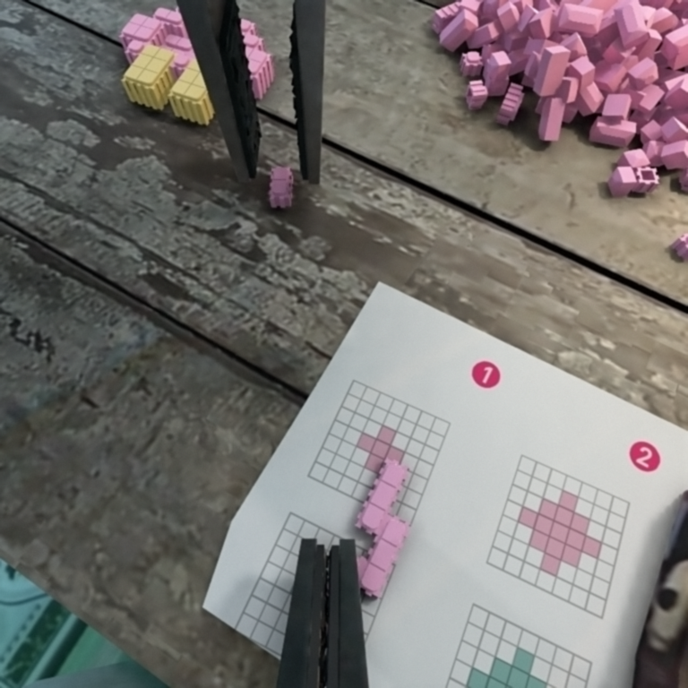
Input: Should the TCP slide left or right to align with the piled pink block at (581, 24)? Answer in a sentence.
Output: Pretty sure it's right.
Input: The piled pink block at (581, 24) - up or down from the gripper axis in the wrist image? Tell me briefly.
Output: Up.
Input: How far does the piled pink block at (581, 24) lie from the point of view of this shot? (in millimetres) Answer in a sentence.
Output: I'd estimate 189 millimeters.
